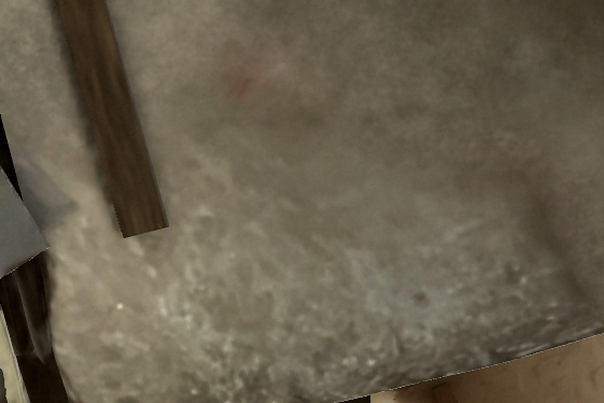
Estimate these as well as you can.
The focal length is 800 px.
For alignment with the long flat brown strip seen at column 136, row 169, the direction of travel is left.
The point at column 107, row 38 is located 11.7 inches from the end effector's fingertips.
